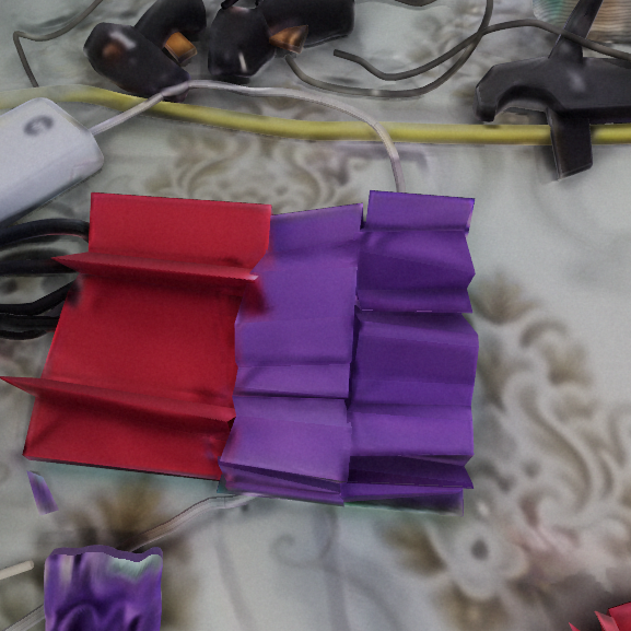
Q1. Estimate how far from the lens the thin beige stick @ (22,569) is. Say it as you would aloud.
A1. two hundred eighty-two millimetres

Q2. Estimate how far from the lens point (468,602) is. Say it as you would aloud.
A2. two hundred sixty-five millimetres

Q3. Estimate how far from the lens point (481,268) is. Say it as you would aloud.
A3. three hundred fifty-four millimetres

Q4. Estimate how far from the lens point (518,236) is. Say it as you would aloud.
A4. three hundred sixty-three millimetres

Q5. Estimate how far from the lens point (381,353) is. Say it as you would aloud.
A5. two hundred eighty-seven millimetres

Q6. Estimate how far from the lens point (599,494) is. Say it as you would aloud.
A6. two hundred eighty-four millimetres

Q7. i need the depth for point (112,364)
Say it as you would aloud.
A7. three hundred twelve millimetres

